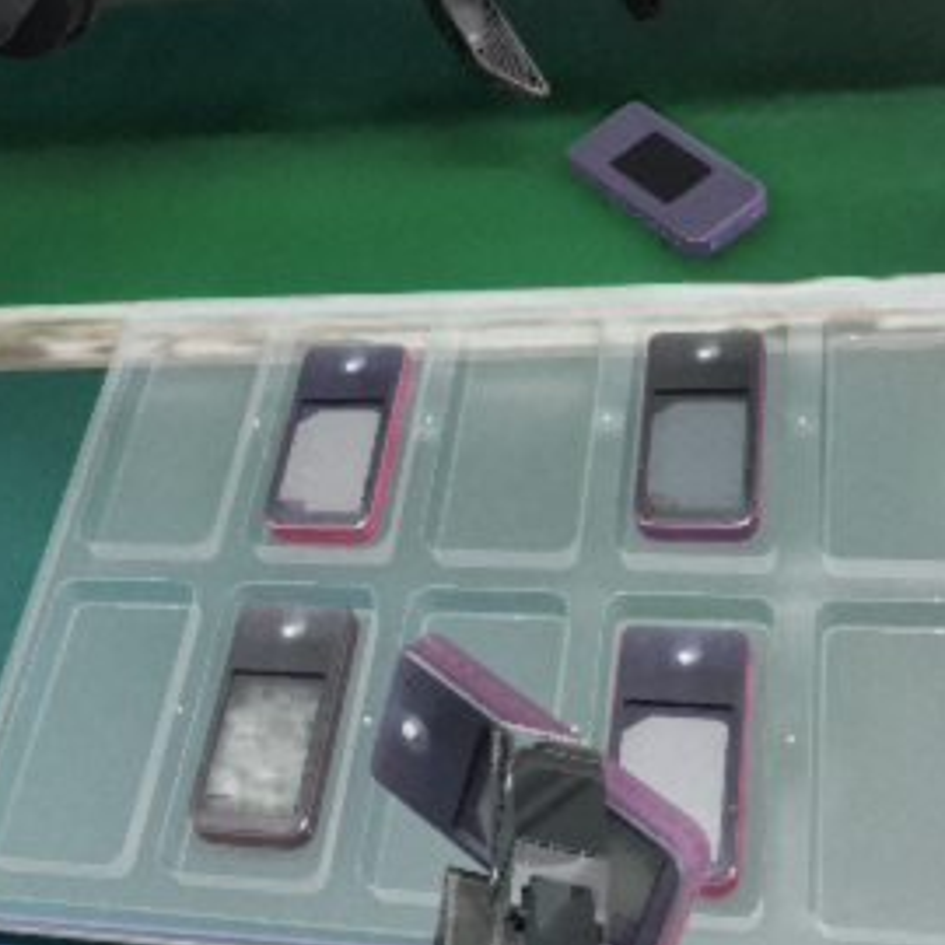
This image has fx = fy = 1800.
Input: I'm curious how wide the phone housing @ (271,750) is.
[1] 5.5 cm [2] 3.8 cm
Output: 1
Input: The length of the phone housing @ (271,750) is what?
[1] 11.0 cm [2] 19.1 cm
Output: 1
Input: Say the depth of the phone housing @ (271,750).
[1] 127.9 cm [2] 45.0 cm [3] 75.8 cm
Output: 3
